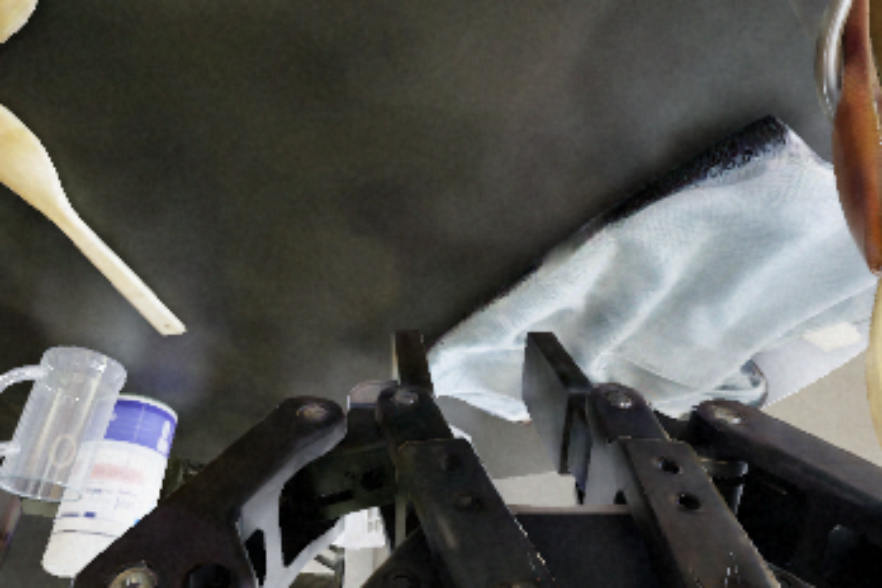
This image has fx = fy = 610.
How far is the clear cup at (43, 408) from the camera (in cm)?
64.5
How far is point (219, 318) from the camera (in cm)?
62.2
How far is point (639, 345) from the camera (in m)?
0.561
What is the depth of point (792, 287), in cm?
49.2
